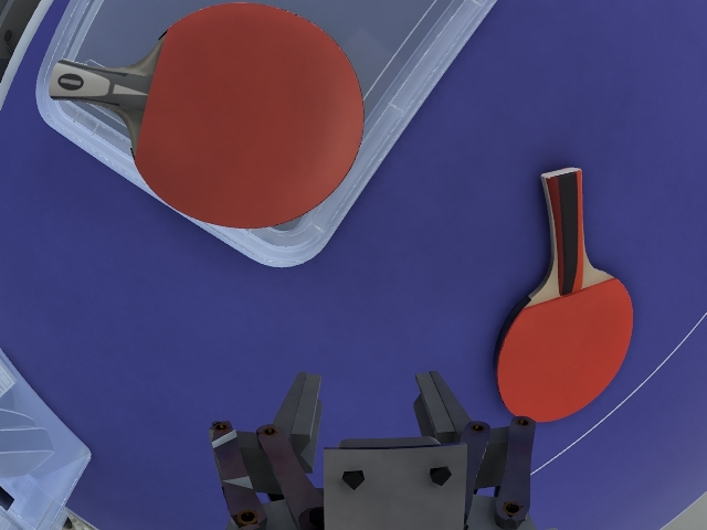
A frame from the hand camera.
The camera is separated from the table tennis paddle at 586,337 by 28.5 centimetres.
The camera is separated from the spot at 618,522 by 47.1 centimetres.
The camera sees the spot at 419,463 at a depth of 6.0 centimetres.
From where the picture was taken, the spot at 108,500 is about 43.7 centimetres away.
From the viewpoint of this photo, the spot at 623,352 is 29.4 centimetres away.
Of the spot at 271,370 and the spot at 257,150, the shallower in depth is the spot at 257,150.
From the lens, the spot at 604,55 is about 21.2 centimetres away.
